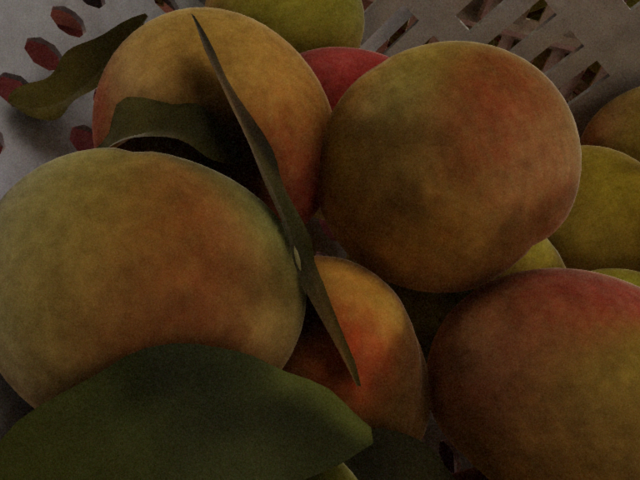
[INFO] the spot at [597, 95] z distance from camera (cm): 27.8
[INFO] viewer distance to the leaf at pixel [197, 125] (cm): 14.1
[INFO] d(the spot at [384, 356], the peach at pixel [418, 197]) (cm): 3.2
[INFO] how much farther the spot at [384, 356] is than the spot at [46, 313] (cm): 3.5
